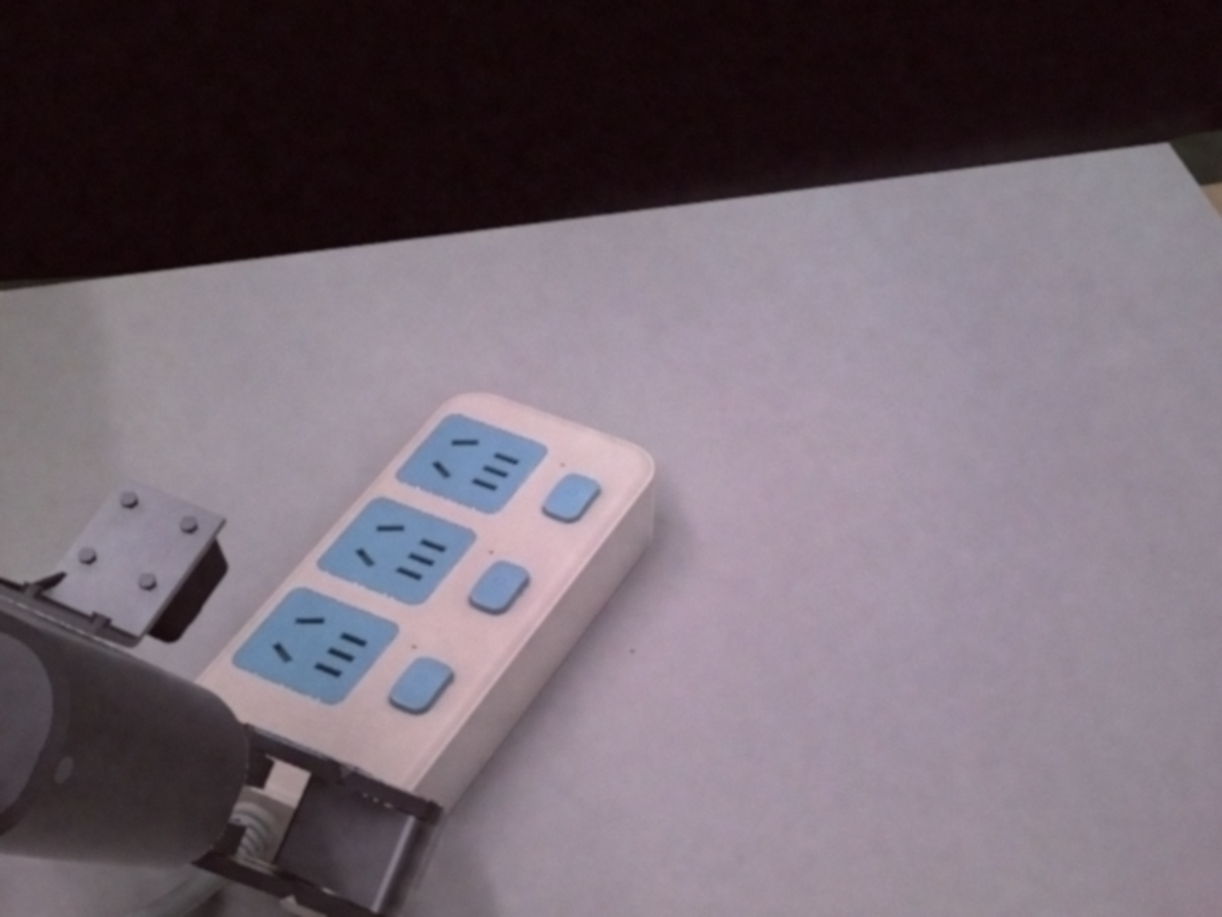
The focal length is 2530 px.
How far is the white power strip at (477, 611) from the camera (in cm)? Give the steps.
Physical size: about 7.4 cm
Edge pixels: (345, 513), (556, 671)
Size in pixels = sqrt((556 - 345)^2 + (671 - 513)^2) = 264 px
Distance = focal length * physical size / size in pixels = 2530 * 7.4 / 264 = 70.9 cm
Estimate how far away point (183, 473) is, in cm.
76.3
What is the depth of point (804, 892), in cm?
64.6
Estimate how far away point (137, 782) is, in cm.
48.7
